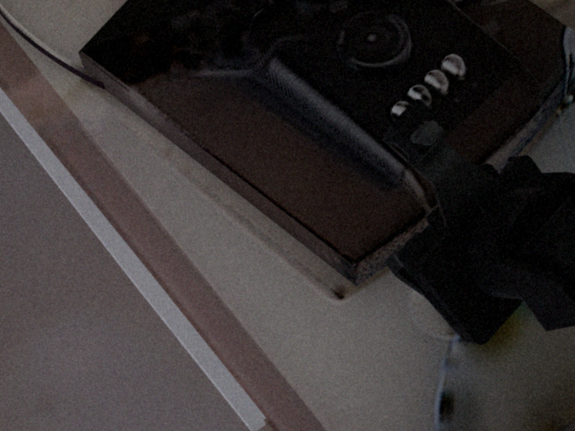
From the lens, the spot at pixel (252,27) is about 111 cm away.
The distance from the camera to the spot at pixel (536,80) is 110 cm.
The picture puts the spot at pixel (181,39) at a depth of 116 cm.
Straight-line distance, the spot at pixel (252,27) to the spot at pixel (412,188): 18 cm.
Looking through the camera, the spot at pixel (422,264) is about 85 cm away.
Out of the spot at pixel (412,188) and the spot at pixel (571,306), the one further from the camera is the spot at pixel (412,188).
